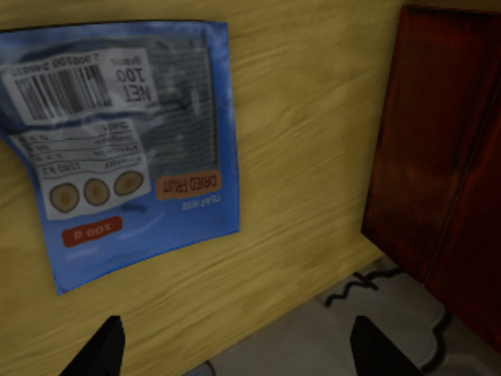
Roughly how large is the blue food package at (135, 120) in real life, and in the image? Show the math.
Physical size ≈ 12.0 cm
Edges: (21, 162), (230, 87)
Size in the image = √((230 - 21)² + (162 - 87)²) = 222 px
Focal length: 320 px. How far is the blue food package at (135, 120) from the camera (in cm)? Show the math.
Depth = focal length · physical size / size in the image = 320 · 12.0 / 222 = 17.3 cm
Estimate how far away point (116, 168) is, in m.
0.180
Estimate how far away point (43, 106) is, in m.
0.153
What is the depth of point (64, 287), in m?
0.211
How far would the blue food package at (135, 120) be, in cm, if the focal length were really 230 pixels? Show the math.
Depth = focal length · physical size / size in the image = 230 · 12.0 / 222 = 12.4 cm
